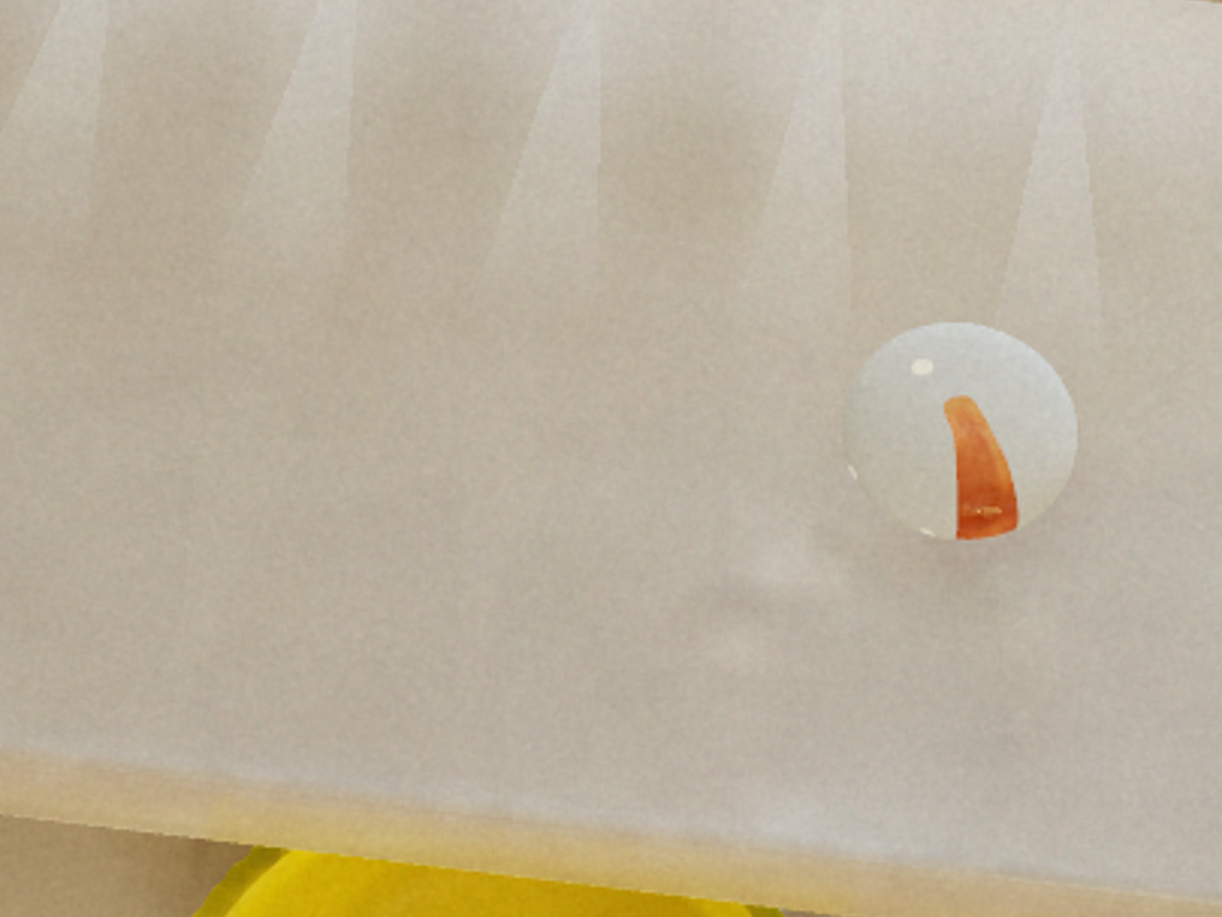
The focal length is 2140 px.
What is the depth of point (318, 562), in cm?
15.9
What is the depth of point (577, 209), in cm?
17.2
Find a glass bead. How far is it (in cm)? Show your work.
Pixel: (939, 447)
Edges: (841, 431), (1076, 431)
Size in the image = 1076 - 841 = 235 px
True size ≈ 1.8 cm
Distance = focal length · true size / size in the image = 2140 · 1.8 / 235 = 16.4 cm
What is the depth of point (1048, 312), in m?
0.171
